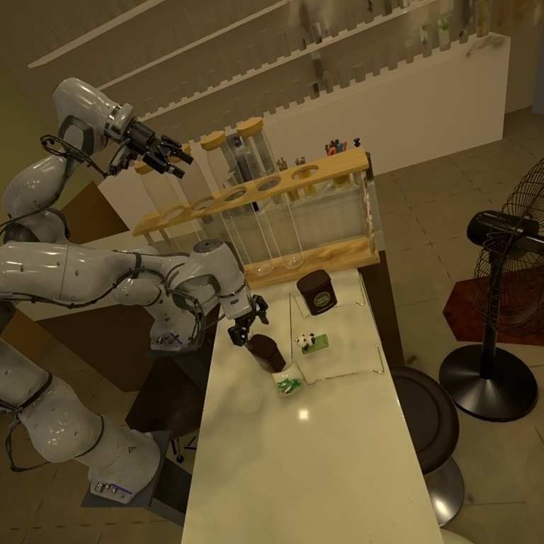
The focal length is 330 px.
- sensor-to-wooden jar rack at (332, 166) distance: 1.1 m.
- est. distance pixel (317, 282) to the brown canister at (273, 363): 0.3 m.
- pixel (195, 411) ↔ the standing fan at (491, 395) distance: 1.6 m.
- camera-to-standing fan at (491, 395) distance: 1.7 m.
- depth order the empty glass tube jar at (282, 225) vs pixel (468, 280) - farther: Pixel (468, 280).
